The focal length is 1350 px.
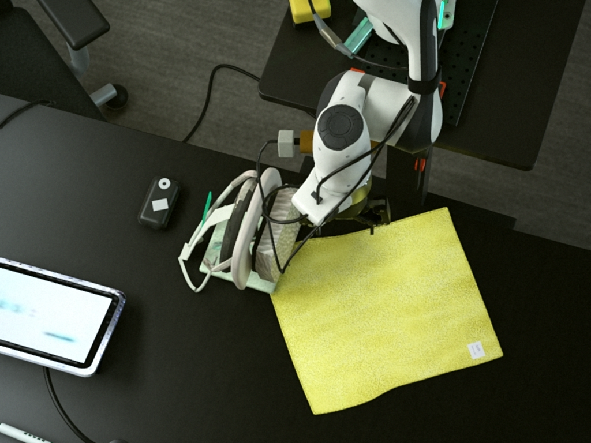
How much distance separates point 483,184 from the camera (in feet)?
11.128

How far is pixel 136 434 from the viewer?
246.7 cm

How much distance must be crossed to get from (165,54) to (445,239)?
4.149 feet

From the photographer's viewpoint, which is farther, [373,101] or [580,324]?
[580,324]

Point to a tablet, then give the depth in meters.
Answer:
(81, 315), 2.482 meters

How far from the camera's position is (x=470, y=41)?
100.58 inches

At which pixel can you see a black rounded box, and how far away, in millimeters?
(155, 199), 2586 millimeters

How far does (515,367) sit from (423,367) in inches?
6.61

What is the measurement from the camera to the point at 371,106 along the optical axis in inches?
80.54

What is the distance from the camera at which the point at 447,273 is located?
254.3cm

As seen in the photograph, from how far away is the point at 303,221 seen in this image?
2242 millimetres

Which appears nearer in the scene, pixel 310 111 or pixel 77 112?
pixel 310 111

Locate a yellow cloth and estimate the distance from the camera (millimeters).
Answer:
(400,288), 2537 millimeters

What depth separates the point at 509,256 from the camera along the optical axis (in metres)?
2.550

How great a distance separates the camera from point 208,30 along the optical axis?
11.729 ft

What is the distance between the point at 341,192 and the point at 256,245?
372 millimetres

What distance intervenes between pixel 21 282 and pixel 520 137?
96.6 cm

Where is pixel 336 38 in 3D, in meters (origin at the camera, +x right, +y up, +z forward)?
(0.066, 0.293, 2.166)

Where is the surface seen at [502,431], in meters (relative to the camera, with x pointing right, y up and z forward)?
(0.373, -0.379, 2.439)

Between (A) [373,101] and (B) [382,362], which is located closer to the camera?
(A) [373,101]
